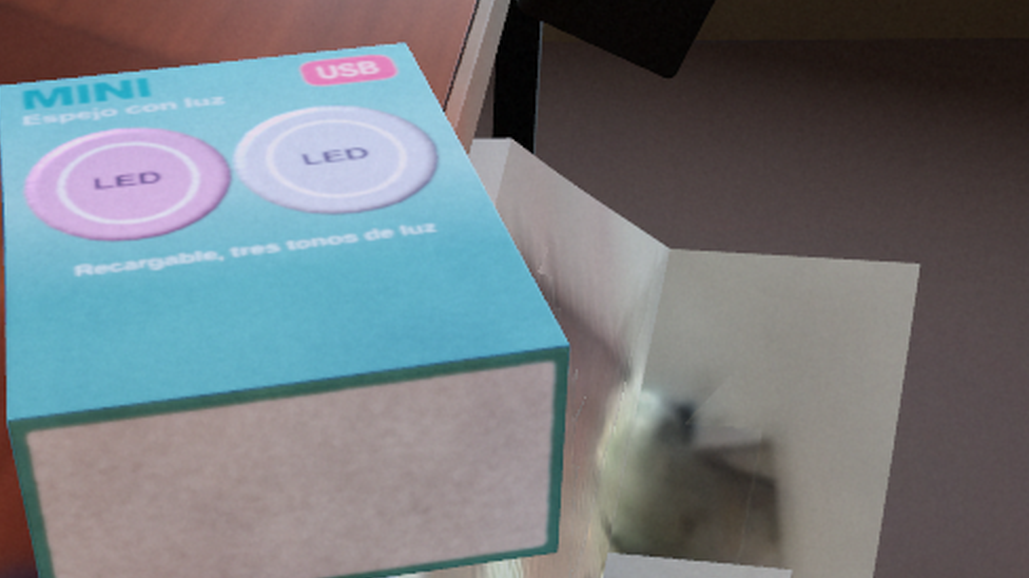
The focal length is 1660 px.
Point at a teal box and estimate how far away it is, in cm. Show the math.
Pixel: (275, 226)
Endpoints: (6, 359), (535, 284)
Span in the image = √((535 - 6)² + (359 - 284)²) = 534 px
Actual span ≈ 9.0 cm
Depth = focal length · actual span / span in the image = 1660 · 9.0 / 534 = 28.0 cm
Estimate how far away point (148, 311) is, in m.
0.279
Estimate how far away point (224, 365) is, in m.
0.266
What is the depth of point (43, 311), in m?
0.279
